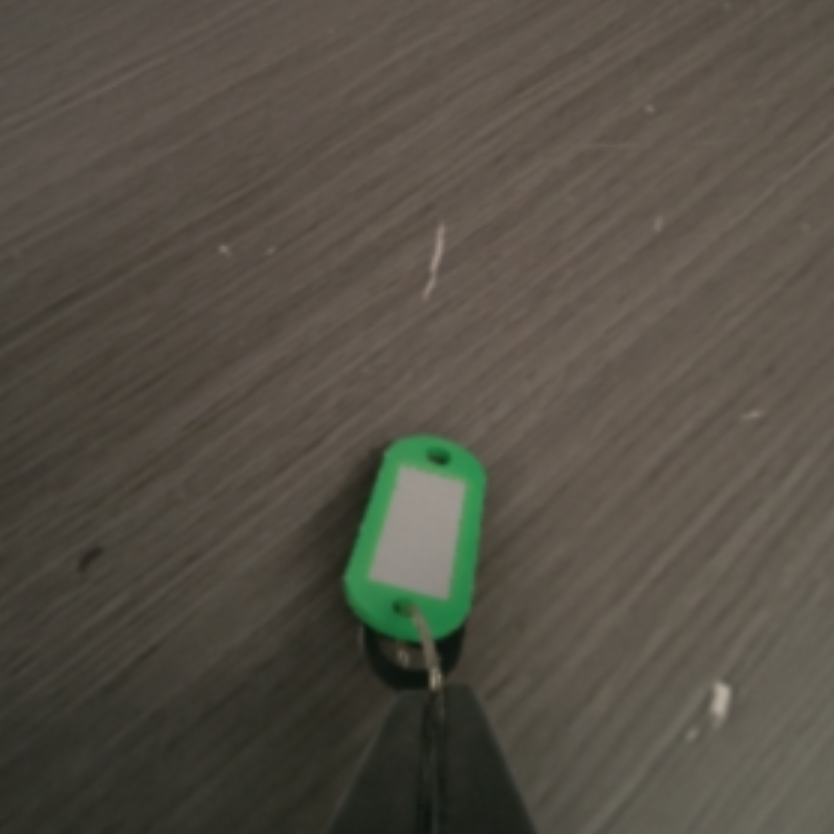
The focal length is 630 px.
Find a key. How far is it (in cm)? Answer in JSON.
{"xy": [412, 526], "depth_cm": 11.9}
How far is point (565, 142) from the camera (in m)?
0.183
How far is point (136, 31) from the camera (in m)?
0.205
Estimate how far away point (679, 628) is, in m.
0.127
